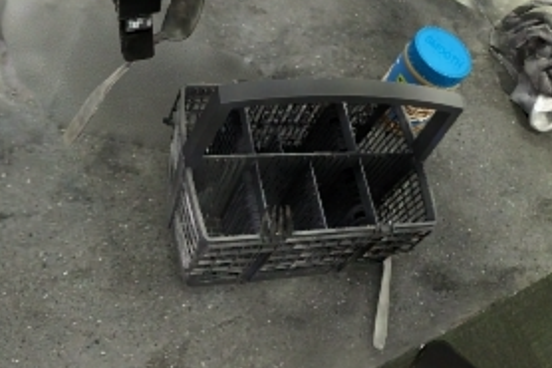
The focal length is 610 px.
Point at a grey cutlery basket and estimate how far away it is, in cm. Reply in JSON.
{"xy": [326, 170], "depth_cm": 56.2}
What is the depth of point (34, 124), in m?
0.558
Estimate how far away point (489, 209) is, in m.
0.749
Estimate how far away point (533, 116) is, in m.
0.835
